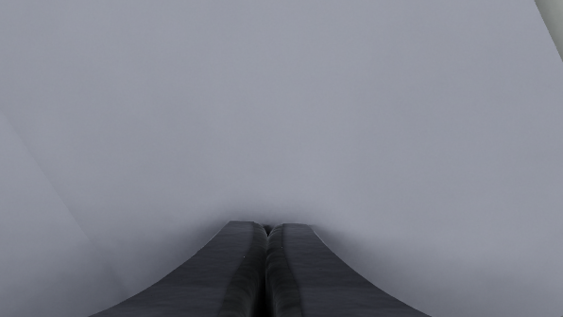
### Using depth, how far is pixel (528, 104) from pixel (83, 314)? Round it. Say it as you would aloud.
seven centimetres

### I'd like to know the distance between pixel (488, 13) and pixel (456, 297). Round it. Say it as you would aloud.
four centimetres

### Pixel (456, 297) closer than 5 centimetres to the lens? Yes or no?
no

